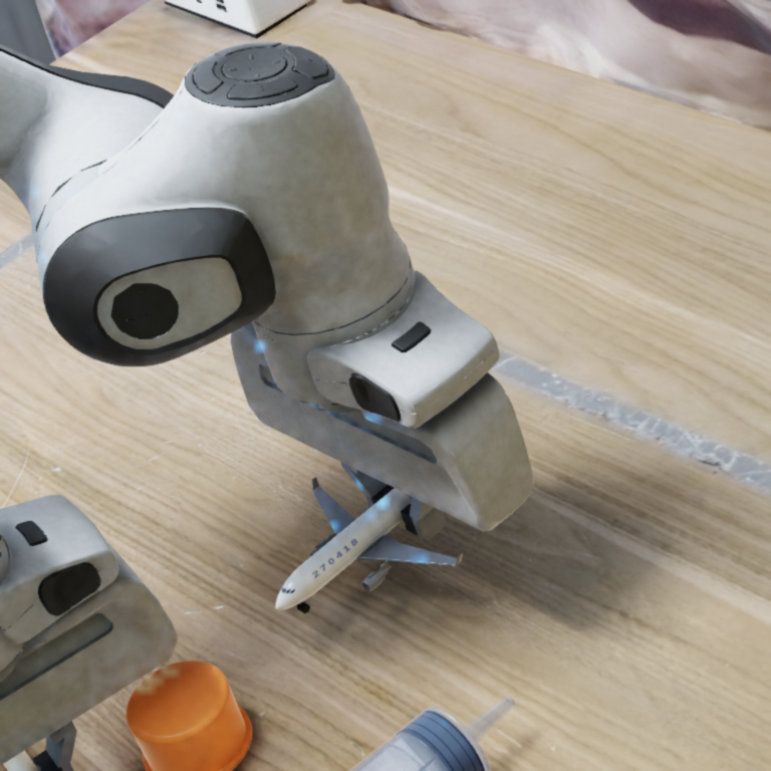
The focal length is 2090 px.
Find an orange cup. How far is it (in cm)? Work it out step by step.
Location: (194, 731)
Edge pixels: (126, 715), (246, 715)
Apparent size = 246 - 126 = 120 px
Real size: about 6.7 cm
Distance = focal length * real size / apparent size = 2090 * 6.7 / 120 = 116.7 cm
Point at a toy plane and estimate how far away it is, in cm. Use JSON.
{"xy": [363, 534], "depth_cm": 114.3}
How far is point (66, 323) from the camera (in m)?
1.014
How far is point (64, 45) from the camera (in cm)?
208.7
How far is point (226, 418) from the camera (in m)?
1.333
